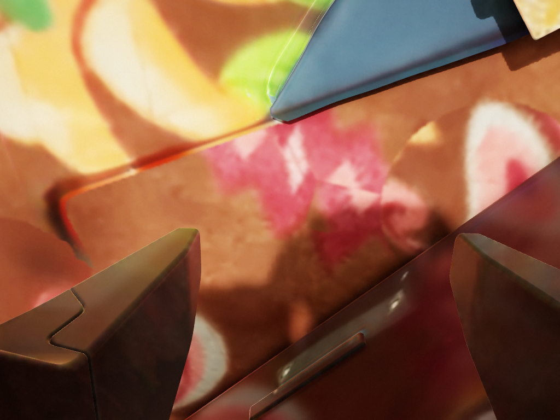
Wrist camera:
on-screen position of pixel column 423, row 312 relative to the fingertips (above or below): below
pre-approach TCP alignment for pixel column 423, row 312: right by 4 centimeters, down by 7 centimeters
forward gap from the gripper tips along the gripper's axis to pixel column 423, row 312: 8 centimeters
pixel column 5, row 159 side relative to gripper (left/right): left
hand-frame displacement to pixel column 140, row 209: left by 7 centimeters, down by 4 centimeters, forward by 12 centimeters
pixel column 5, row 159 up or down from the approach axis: down
